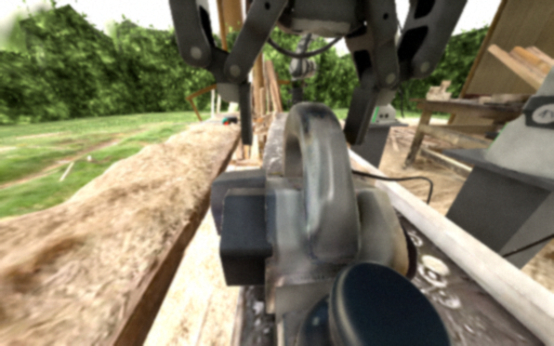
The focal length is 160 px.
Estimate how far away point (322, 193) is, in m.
0.10
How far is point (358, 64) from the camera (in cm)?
11.0
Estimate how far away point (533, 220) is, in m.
0.36
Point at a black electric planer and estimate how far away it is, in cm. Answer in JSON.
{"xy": [352, 240], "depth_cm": 10.5}
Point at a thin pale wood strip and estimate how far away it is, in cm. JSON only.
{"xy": [442, 233], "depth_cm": 19.0}
